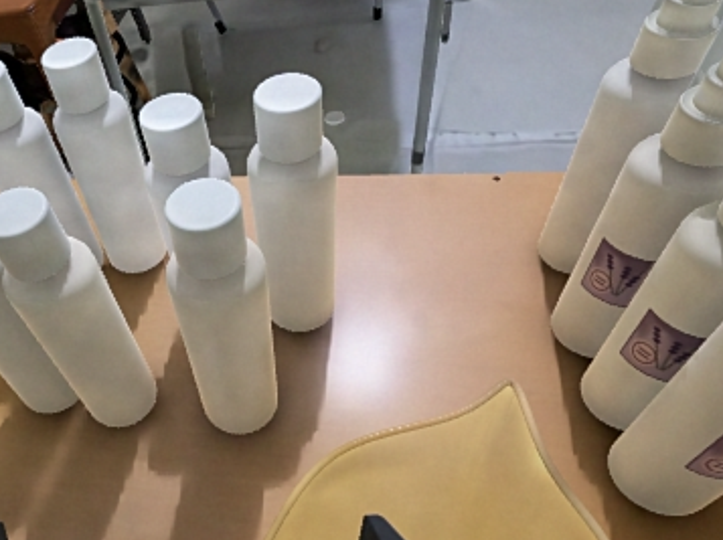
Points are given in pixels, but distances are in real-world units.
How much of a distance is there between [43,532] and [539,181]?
341 millimetres

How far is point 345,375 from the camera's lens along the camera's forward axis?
0.302m

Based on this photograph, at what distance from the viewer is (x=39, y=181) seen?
0.901ft

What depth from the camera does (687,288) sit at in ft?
0.751

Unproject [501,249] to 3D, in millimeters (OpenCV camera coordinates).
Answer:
(69, -8, 364)

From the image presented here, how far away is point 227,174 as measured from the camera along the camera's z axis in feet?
0.831

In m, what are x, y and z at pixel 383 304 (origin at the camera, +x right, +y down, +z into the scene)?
(0.007, 0.020, 0.334)

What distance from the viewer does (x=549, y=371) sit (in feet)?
1.022

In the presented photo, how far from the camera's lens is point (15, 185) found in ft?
0.883

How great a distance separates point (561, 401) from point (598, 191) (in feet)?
0.318

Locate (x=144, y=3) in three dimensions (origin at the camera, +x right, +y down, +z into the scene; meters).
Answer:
(-0.425, -0.507, 1.123)

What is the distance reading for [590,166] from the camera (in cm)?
30.5

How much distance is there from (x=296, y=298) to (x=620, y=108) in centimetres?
15.2

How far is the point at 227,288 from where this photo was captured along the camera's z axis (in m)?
0.200

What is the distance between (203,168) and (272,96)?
42 mm

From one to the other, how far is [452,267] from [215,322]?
7.01 inches

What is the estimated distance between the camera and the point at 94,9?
3.554 feet
